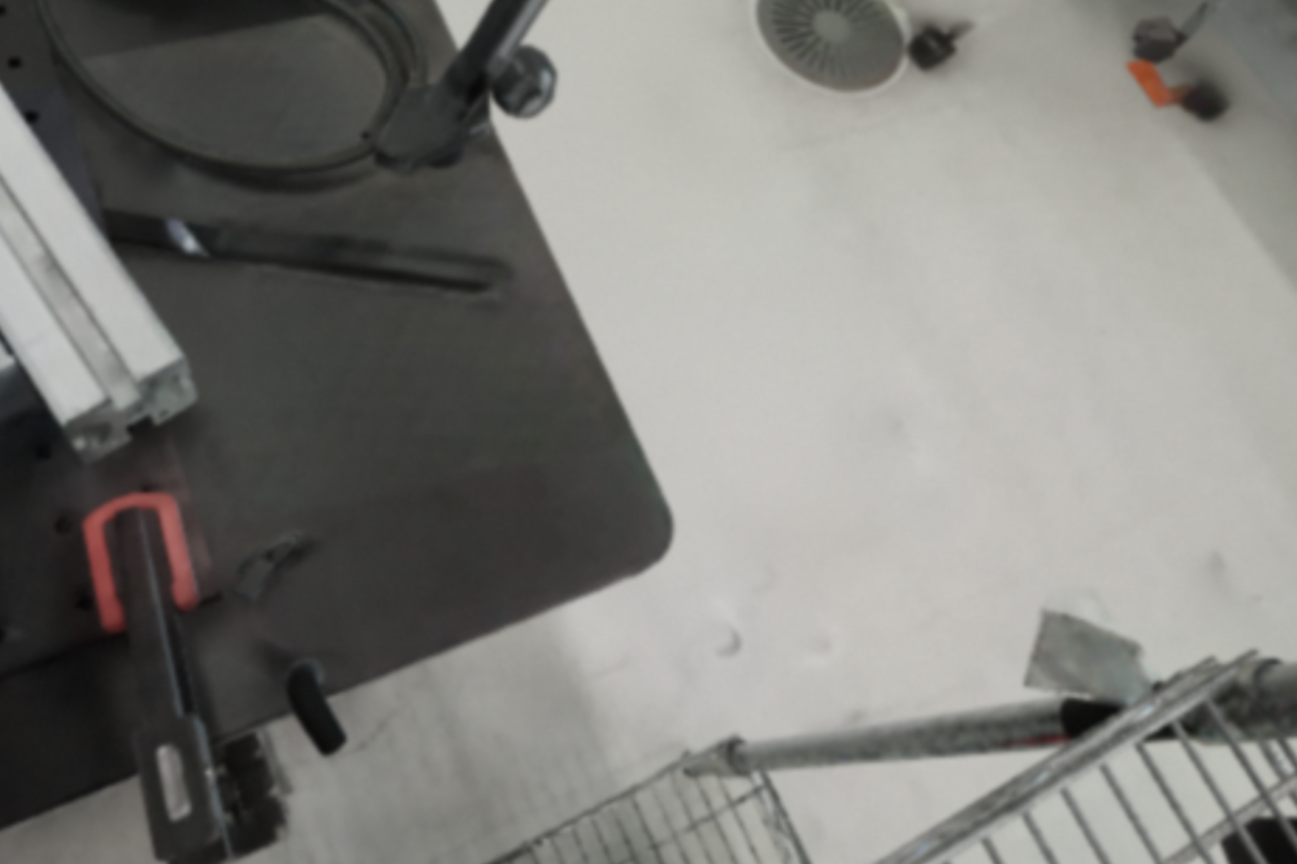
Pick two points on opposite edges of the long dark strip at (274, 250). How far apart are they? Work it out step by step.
Physical span ≈ 14.6 cm
Endpoints: (104, 225), (500, 285)
Span in pixels = √((500 − 104)² + (285 − 225)²) = 401 px
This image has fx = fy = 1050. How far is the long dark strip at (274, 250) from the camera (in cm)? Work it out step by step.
Depth = focal length × physical span ÷ span in pixels = 1050 × 14.6 ÷ 401 = 38.2 cm
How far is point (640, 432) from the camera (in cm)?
121.1
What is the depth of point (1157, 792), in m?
1.153
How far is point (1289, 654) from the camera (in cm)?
125.5
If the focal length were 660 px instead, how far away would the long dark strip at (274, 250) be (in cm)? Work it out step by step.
Depth = focal length × physical span ÷ span in pixels = 660 × 14.6 ÷ 401 = 24.0 cm
